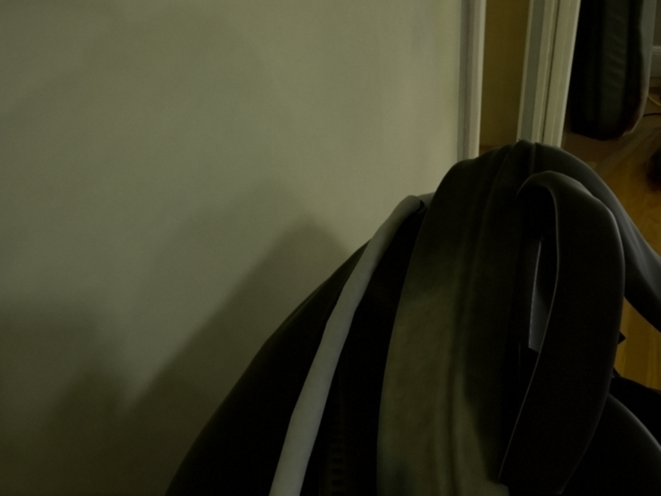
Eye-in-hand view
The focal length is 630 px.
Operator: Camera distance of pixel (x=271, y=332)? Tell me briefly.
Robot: The camera is separated from pixel (x=271, y=332) by 43.6 cm.
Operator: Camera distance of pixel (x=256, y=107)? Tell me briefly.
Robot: The camera is separated from pixel (x=256, y=107) by 36.5 cm.
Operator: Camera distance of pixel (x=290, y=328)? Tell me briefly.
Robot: The camera is separated from pixel (x=290, y=328) by 22.0 cm.
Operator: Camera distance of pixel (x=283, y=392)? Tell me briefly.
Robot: The camera is separated from pixel (x=283, y=392) by 18.4 cm.
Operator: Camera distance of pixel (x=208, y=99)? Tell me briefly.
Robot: The camera is separated from pixel (x=208, y=99) by 32.1 cm.
